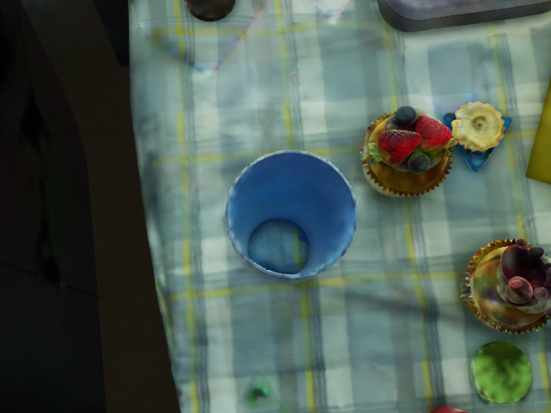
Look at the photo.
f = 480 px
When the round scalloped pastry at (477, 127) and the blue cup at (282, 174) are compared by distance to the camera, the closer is the blue cup.
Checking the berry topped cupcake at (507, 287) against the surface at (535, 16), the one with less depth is the berry topped cupcake at (507, 287).
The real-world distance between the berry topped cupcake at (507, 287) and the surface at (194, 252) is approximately 0.223 m.
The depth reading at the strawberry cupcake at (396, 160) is 0.340 m.
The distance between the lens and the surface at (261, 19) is 0.436 m.
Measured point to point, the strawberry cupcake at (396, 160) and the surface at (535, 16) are 0.218 m apart.
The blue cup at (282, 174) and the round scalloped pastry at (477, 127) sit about 0.180 m from each other.
